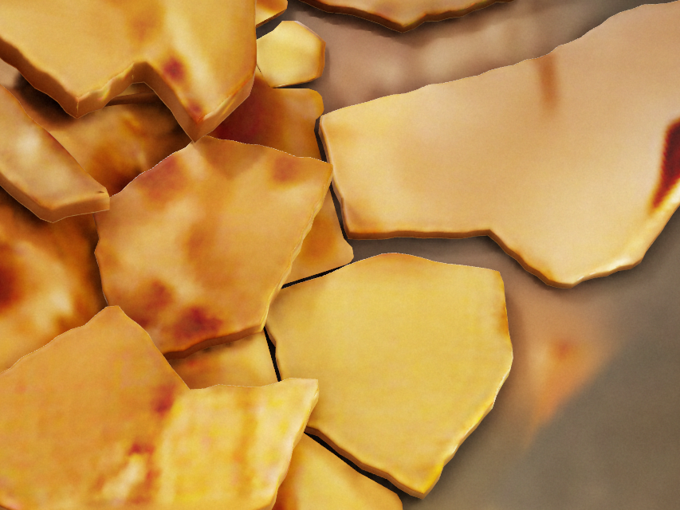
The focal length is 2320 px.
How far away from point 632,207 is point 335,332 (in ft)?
0.209

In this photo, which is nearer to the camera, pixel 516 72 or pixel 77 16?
pixel 77 16

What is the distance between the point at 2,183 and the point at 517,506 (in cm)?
11.1

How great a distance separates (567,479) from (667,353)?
0.105ft

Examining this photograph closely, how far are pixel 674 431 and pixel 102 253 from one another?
0.111 metres

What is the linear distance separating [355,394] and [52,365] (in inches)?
2.25

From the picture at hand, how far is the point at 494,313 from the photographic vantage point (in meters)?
0.433

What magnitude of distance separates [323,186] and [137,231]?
35 millimetres

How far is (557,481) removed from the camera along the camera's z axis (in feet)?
1.408

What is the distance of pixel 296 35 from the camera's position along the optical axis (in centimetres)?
45.4

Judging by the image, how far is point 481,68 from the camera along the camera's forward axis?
1.504 ft

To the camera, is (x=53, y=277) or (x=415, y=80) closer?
(x=53, y=277)

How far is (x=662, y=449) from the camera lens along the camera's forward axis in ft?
1.419

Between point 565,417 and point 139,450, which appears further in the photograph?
point 565,417

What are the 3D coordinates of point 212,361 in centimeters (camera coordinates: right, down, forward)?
(-2.3, 1.9, 42.3)

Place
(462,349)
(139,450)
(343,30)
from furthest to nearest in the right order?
(343,30) → (462,349) → (139,450)

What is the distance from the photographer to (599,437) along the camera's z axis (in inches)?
17.03

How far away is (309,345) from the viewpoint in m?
0.428

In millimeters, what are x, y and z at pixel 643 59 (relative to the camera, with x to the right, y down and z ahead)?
(60, -38, 457)

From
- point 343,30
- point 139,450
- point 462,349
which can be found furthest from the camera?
point 343,30

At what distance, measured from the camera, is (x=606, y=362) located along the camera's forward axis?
1.437ft

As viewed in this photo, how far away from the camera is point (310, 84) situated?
0.455m

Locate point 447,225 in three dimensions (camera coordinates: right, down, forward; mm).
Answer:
(20, -6, 441)
